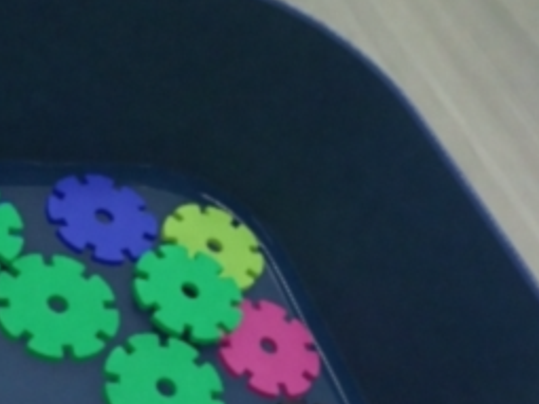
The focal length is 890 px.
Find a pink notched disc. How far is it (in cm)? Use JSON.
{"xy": [288, 350], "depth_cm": 25.5}
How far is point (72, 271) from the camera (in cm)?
23.7
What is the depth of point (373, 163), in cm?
25.6
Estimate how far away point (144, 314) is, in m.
0.24
